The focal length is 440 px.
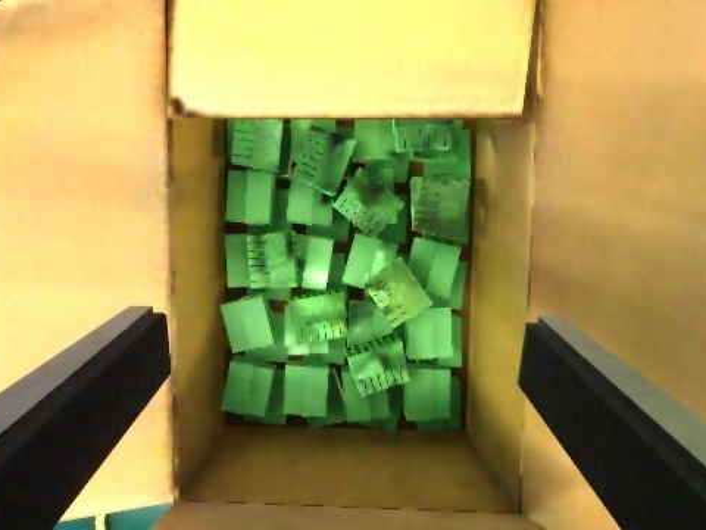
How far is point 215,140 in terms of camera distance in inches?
8.27

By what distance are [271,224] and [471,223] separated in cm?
10.3

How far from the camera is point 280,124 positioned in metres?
0.19

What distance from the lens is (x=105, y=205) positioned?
0.508ft

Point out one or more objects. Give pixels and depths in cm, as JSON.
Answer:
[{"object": "green plug", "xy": [374, 355], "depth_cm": 19.9}]

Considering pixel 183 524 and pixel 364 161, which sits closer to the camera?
pixel 183 524

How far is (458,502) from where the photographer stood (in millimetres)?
176

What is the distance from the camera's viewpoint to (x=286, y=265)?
19.7cm

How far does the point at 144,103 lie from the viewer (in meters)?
0.16

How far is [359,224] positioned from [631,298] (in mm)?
106

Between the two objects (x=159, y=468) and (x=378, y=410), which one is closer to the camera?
(x=159, y=468)

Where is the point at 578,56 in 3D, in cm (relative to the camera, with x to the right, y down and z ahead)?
(7.3, -6.7, 14.6)

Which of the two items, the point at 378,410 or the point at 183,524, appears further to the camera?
the point at 378,410

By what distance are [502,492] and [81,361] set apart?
179 mm

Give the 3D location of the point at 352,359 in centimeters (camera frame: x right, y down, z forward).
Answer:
(-0.1, 4.2, 19.8)

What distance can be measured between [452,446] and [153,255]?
0.17m

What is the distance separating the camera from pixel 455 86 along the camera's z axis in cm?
15.4

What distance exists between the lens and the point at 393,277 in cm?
19.8
